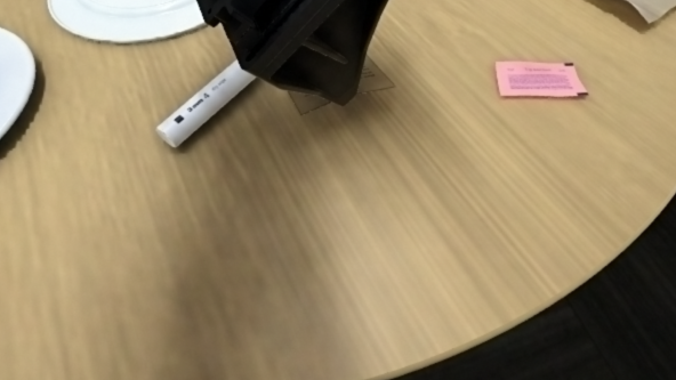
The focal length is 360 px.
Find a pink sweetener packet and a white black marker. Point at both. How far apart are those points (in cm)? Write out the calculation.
Pink sweetener packet: at (517, 81), depth ≈ 26.7 cm
White black marker: at (200, 114), depth ≈ 23.8 cm
Offset across the image ≈ 22.3 cm
Depth offset = 26.7 − 23.8 = 2.9 cm
Straight-line distance = √(offset across the image² + depth offset²) = √(22.3² + 2.9²) = 22.5 cm
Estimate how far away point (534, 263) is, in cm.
19.6
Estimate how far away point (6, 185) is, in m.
0.225
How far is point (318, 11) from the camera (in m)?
0.134
